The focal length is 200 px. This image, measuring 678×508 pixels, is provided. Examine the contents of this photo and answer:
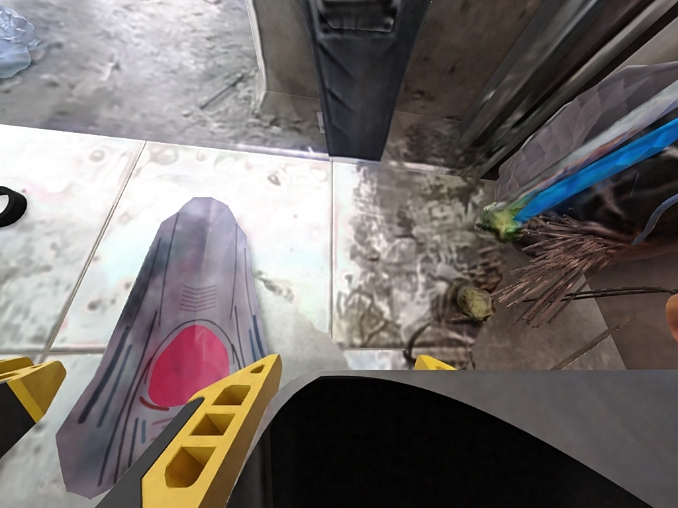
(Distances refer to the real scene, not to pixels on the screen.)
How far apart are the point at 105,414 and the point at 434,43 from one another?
97.4 centimetres

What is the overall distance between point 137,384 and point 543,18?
1031 millimetres

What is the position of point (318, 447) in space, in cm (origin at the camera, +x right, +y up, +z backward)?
(-0.2, -1.6, -1.7)

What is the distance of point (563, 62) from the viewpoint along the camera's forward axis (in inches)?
15.97

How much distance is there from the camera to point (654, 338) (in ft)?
1.157

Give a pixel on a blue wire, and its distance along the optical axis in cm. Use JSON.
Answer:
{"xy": [645, 232], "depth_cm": 25.8}

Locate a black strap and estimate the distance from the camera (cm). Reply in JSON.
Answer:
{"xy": [14, 207], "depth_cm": 33.0}

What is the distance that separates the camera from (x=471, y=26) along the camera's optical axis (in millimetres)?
531

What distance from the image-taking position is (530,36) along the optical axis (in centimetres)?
49.9

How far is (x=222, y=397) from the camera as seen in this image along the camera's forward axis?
81 millimetres

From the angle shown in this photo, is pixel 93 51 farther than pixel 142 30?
No

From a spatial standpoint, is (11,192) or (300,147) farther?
(300,147)

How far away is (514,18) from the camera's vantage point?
51.6 centimetres

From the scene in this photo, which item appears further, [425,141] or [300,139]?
[425,141]

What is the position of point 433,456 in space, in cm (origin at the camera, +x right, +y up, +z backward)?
(0.8, -1.7, -1.7)

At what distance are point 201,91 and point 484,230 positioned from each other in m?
0.916

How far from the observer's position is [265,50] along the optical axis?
0.585 m

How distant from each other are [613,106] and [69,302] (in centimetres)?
86.1

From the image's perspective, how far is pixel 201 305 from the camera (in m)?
0.320
